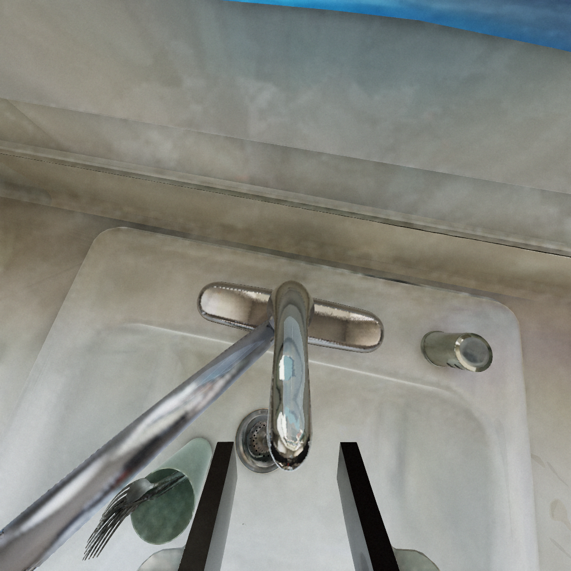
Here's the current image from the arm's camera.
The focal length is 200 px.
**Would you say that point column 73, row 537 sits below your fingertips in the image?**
yes

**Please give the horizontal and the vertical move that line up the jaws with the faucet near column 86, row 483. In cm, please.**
11.6 centimeters to the left, then 4.8 centimeters down

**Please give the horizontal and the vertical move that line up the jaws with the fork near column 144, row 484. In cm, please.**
20.1 centimeters to the left, then 25.6 centimeters down

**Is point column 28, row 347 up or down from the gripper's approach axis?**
down

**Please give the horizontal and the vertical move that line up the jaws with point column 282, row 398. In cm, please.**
0.2 centimeters to the left, then 1.8 centimeters up

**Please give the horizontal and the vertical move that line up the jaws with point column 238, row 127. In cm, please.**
3.5 centimeters to the left, then 16.3 centimeters up

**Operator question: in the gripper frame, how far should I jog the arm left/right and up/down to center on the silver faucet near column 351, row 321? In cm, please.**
8.4 centimeters to the right, then 2.4 centimeters down

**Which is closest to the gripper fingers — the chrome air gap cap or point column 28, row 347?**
the chrome air gap cap

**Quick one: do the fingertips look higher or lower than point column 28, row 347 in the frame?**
lower

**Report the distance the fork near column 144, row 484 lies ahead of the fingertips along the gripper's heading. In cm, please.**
13.4 centimeters

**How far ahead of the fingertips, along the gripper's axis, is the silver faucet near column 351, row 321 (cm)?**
17.6 centimeters

